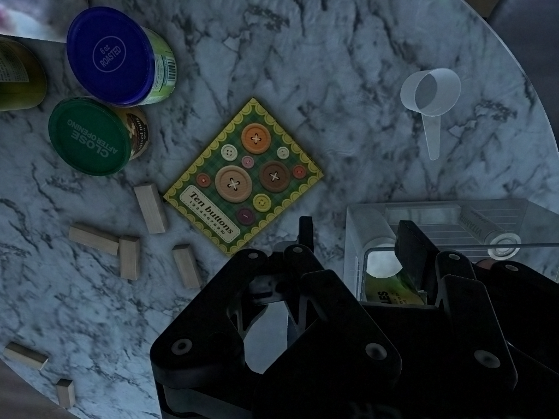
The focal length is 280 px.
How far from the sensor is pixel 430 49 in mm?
324

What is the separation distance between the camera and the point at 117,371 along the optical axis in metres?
0.58

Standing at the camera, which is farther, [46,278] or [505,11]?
[505,11]

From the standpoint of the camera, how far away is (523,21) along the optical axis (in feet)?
1.77

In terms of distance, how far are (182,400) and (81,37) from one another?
0.34 metres

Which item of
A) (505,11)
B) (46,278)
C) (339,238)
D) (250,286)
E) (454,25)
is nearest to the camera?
(250,286)

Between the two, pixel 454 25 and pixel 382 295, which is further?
pixel 382 295

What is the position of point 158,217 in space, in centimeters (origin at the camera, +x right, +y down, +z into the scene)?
(-17.7, 1.2, 41.4)

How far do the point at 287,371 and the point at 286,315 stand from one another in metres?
0.37

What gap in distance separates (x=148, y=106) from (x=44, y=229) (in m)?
0.28

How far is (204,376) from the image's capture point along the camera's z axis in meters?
0.07

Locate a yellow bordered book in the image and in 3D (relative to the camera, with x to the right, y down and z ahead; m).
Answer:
[222,193], at (-0.080, -0.023, 0.397)

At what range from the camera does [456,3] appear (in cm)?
30.5

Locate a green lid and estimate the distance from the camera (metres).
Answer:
(90,128), 0.314 metres

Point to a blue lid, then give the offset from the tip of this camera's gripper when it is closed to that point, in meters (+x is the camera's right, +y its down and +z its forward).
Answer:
(99,38), offset (-0.220, -0.181, 0.112)

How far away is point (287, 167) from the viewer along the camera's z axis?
37.1 centimetres

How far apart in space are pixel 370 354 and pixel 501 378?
28mm

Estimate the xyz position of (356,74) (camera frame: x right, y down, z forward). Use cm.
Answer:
(9.1, -16.1, 33.8)

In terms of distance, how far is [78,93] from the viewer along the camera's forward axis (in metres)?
0.36

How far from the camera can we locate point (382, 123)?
1.178 ft

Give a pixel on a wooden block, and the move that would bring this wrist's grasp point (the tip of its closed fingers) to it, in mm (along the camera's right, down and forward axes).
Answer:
(188, 267), offset (-186, 78, 281)

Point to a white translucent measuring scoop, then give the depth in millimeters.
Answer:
(426,91), 341 millimeters
